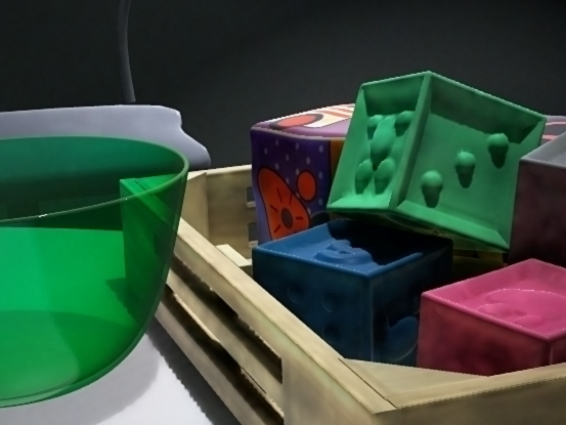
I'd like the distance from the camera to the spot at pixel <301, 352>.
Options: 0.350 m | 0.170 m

0.350 m

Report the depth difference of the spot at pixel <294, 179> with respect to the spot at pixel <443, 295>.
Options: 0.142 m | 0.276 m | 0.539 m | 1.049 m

0.142 m

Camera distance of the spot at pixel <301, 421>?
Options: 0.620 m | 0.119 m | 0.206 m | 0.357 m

0.357 m

